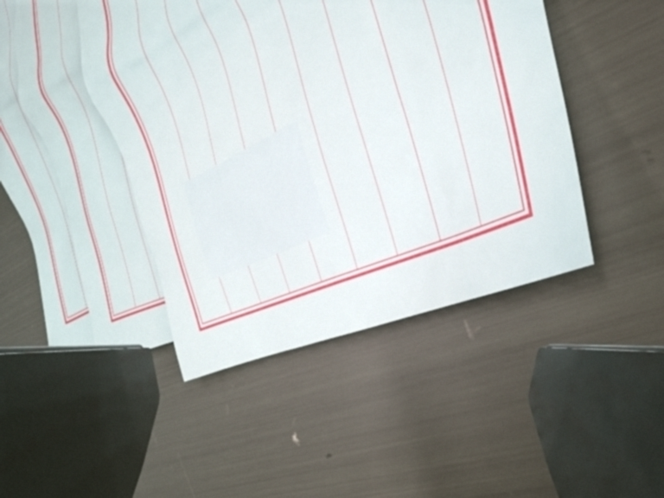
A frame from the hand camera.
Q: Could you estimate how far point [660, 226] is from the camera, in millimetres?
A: 191 millimetres
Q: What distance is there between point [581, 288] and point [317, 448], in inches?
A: 4.6 inches
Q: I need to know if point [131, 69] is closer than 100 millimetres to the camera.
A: no
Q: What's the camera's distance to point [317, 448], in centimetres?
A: 26.9 centimetres
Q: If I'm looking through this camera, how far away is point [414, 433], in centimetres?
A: 24.3 centimetres
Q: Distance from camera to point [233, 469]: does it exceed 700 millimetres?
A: no
